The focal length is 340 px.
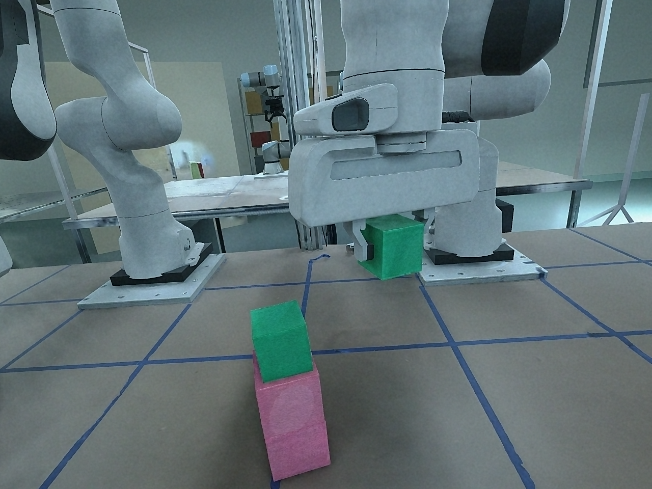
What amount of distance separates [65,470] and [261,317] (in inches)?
11.43

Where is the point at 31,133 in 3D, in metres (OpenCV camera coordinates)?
(-0.338, -0.127, 0.386)

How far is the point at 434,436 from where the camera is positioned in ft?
1.207

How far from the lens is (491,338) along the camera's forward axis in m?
0.518

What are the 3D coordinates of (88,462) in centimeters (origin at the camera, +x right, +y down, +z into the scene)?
(-26.4, 24.2, 37.4)

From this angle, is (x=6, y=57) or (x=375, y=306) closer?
(x=6, y=57)

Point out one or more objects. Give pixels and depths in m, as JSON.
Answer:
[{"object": "green cube", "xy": [288, 326], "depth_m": 0.294}, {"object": "pink block", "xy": [284, 411], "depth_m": 0.309}]

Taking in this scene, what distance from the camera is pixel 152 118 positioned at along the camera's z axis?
66.5 centimetres

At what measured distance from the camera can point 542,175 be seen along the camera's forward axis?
1694 millimetres

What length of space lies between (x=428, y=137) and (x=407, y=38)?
0.284 feet

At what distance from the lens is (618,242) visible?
821mm

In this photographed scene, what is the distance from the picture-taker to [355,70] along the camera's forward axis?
273 millimetres

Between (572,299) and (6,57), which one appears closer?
(6,57)

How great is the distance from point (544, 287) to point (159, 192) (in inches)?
32.58

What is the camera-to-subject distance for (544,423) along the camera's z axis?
373 millimetres

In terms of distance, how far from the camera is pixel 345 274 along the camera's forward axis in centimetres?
77.8

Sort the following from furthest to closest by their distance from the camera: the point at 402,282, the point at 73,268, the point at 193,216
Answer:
the point at 193,216
the point at 73,268
the point at 402,282

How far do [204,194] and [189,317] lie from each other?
1.480 meters
